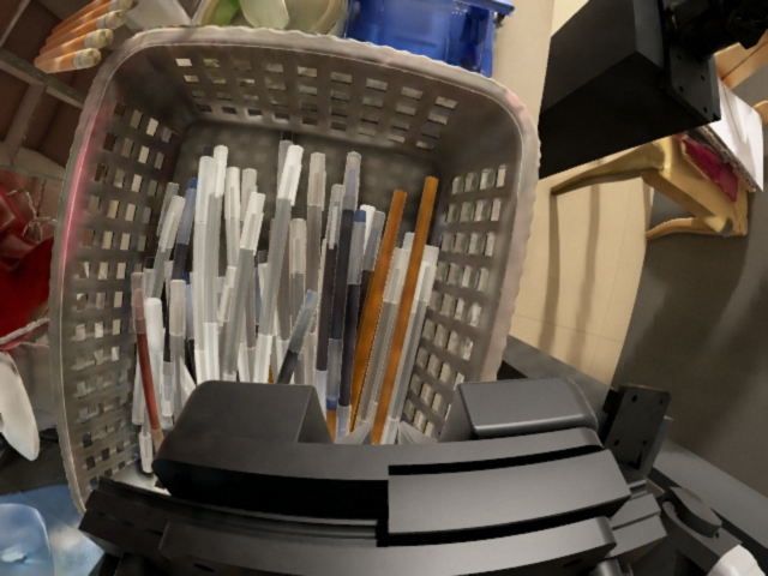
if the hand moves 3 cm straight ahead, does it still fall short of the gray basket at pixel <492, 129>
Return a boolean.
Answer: true
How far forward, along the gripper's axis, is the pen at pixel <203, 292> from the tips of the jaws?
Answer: 5.7 cm
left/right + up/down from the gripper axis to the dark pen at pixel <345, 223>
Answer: 2.1 cm left, 7.1 cm up
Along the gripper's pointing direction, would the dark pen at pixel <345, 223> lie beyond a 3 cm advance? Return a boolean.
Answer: true
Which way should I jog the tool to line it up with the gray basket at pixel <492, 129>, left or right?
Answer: right
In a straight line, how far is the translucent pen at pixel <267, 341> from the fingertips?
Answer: 7.6 cm
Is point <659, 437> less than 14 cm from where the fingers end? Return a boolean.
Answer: false
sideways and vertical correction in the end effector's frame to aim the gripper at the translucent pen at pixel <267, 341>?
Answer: 6.2 cm left, 1.9 cm up
